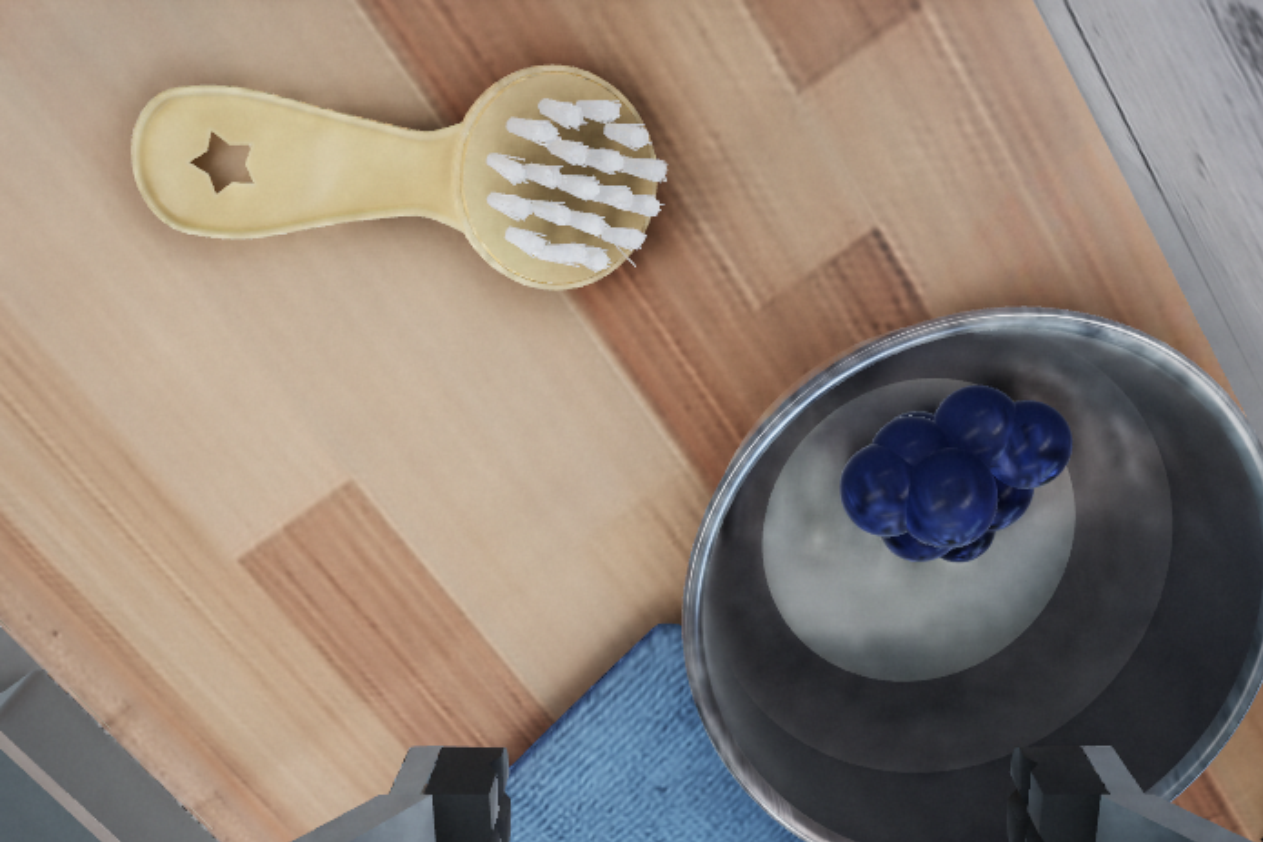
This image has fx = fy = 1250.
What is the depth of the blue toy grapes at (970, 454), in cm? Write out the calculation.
True size ≈ 4.0 cm
Opposite edges: (881, 539), (1027, 400)
Size in pixels = √((1027 − 881)² + (539 − 400)²) = 202 px
Distance = focal length × true size ÷ size in pixels = 1250 × 4.0 ÷ 202 = 24.8 cm
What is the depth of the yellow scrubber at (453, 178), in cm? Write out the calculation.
True size ≈ 9.9 cm
Opposite edges: (134, 178), (666, 178)
Size in pixels = 666 − 134 = 532 px
Distance = focal length × true size ÷ size in pixels = 1250 × 9.9 ÷ 532 = 23.3 cm
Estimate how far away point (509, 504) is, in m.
0.267
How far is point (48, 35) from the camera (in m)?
0.228
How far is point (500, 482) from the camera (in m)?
0.265
